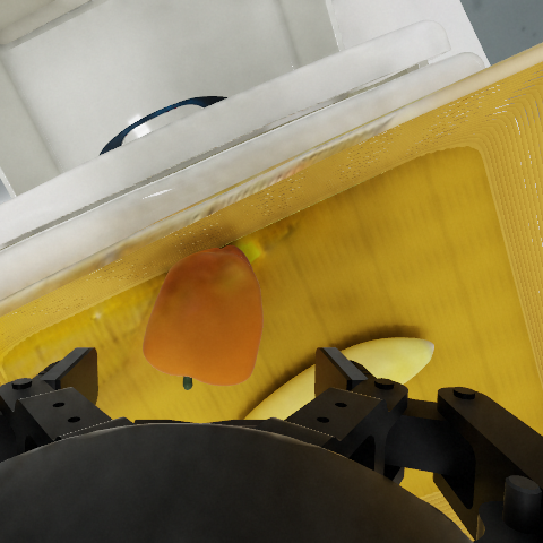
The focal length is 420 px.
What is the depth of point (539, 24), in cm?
119.5
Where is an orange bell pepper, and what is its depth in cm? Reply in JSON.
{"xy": [209, 344], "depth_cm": 21.6}
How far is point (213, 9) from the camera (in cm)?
50.6
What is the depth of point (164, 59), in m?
0.522
